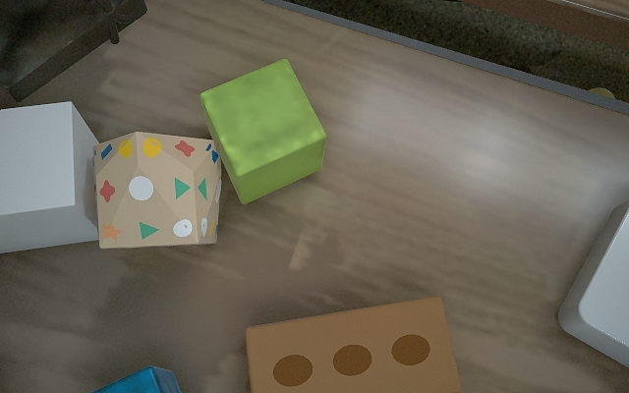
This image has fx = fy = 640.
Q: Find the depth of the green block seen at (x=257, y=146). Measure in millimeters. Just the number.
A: 352
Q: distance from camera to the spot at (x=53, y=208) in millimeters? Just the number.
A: 321
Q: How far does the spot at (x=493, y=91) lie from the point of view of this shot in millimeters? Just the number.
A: 432
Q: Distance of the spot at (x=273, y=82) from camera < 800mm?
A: Yes
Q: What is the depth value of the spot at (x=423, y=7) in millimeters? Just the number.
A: 1473
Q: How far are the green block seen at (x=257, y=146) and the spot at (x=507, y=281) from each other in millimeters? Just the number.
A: 169
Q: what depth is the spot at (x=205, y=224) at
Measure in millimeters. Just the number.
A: 337
